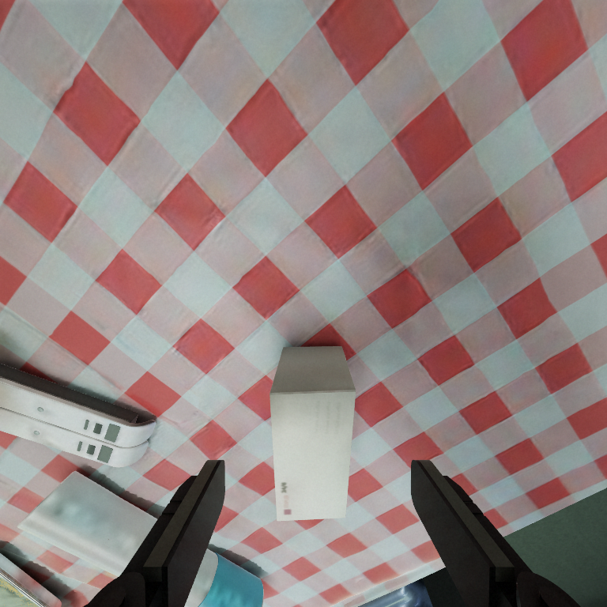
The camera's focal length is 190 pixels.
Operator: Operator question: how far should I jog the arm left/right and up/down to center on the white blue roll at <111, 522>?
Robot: left: 209 millimetres, then down: 154 millimetres
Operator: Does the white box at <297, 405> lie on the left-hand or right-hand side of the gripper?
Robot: left
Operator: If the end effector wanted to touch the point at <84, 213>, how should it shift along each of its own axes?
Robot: left: 172 millimetres, then up: 147 millimetres, then forward: 55 millimetres
